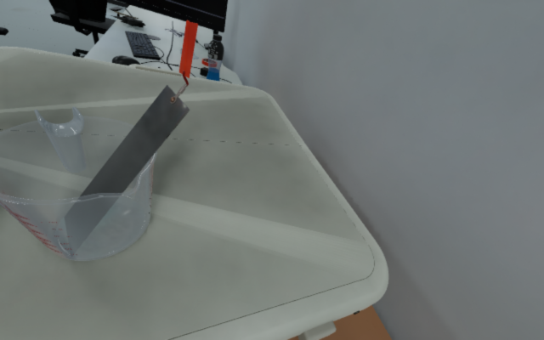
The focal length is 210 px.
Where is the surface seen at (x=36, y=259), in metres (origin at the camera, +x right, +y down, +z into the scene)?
(-0.181, 0.069, 0.160)

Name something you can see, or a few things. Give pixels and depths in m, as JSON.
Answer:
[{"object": "metal plate", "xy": [116, 173], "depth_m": 0.166}]

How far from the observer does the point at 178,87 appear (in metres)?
0.445

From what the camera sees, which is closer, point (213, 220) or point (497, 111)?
point (213, 220)

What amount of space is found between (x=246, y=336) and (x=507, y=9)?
19.28 inches

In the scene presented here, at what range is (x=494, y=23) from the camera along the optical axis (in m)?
0.287

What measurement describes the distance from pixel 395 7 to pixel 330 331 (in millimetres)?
556

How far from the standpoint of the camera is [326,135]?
0.602 meters

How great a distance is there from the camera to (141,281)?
0.168 metres

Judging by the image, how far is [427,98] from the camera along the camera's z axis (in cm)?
36.3

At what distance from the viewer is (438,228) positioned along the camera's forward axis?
351mm

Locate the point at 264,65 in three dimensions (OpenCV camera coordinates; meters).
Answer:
(-0.035, -0.503, 0.998)

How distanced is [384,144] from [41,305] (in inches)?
20.27

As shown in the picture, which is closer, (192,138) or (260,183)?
(260,183)

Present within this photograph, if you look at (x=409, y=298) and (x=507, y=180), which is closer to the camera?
(x=507, y=180)

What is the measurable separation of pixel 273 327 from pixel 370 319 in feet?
1.200

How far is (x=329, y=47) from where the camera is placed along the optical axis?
0.588 metres

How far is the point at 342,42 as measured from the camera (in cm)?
54.4
